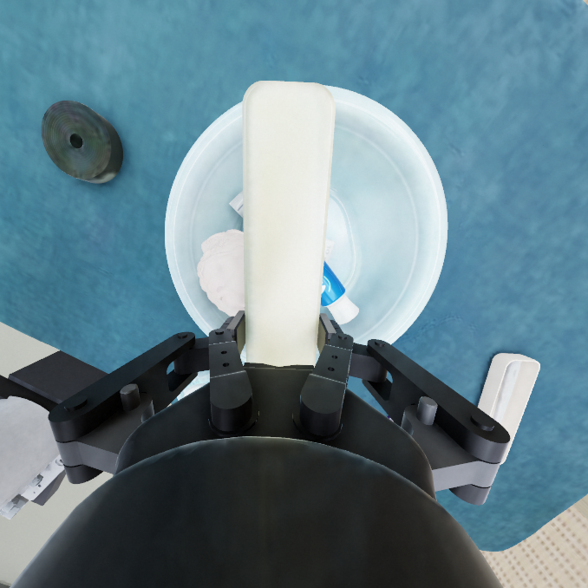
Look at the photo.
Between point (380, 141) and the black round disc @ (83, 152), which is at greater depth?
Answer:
The black round disc @ (83, 152).
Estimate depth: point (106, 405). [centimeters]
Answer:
6.1 cm.
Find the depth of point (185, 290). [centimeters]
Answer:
18.5 cm.
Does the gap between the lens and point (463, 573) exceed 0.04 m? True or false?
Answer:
False.
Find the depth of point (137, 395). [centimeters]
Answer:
6.8 cm.
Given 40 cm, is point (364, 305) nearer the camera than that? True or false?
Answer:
True.
